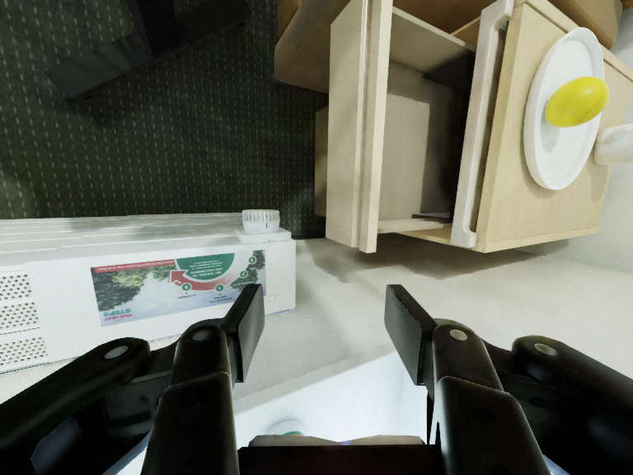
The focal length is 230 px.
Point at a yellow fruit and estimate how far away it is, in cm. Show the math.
Position in the image: (587, 98)
Opposite edges: (566, 82), (586, 122)
Size in pixels = sqrt((586 - 566)**2 + (122 - 82)**2) = 45 px
True size ~ 7.0 cm
Depth = focal length * true size / size in pixels = 230 * 7.0 / 45 = 35.8 cm
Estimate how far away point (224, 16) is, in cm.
71.6
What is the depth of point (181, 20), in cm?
67.1
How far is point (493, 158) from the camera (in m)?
0.390
